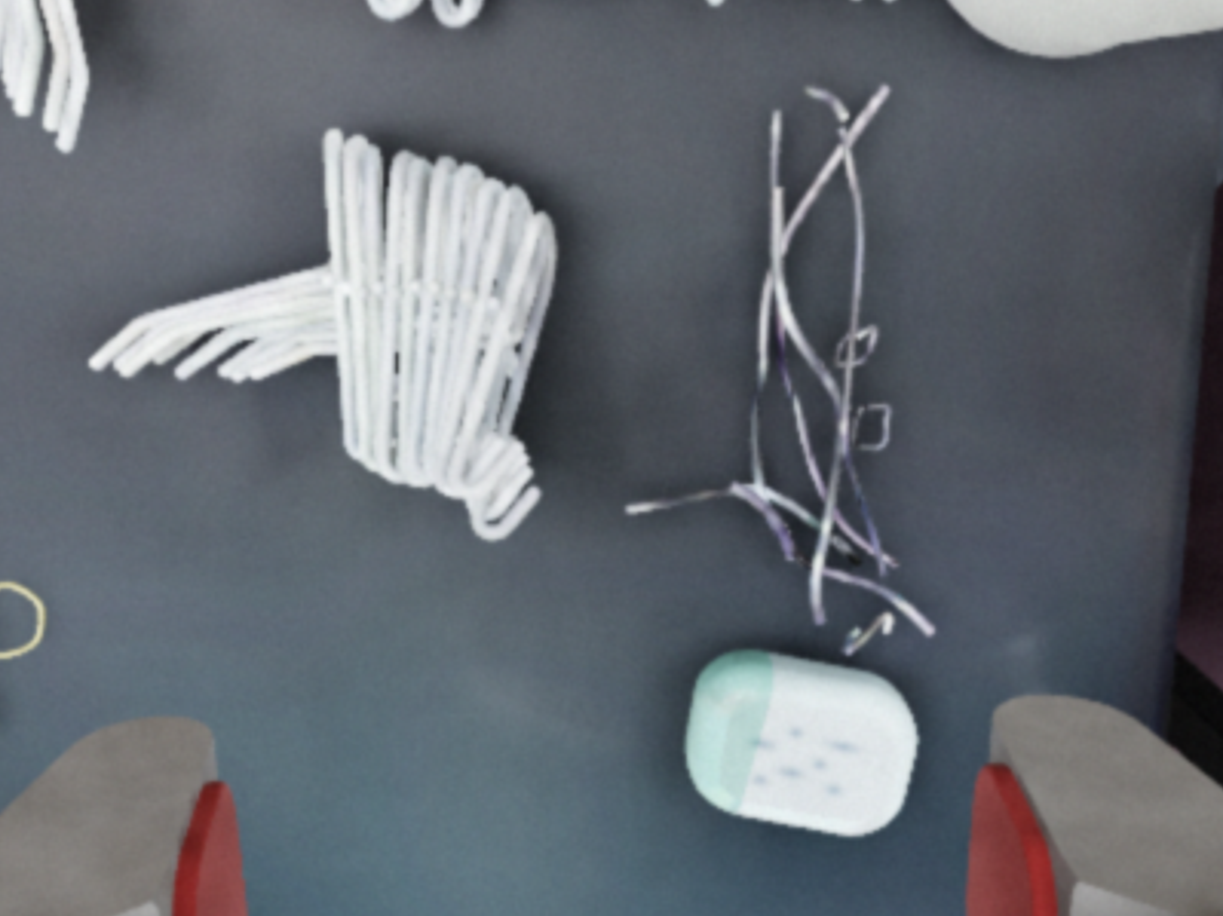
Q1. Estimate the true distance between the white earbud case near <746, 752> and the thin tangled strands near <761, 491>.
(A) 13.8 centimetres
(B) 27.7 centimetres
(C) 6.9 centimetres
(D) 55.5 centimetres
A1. C

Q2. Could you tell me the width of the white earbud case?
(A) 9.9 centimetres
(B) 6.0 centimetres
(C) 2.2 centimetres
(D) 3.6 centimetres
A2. B

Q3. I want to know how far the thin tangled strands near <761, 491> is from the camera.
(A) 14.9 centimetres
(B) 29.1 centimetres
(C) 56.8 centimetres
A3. B

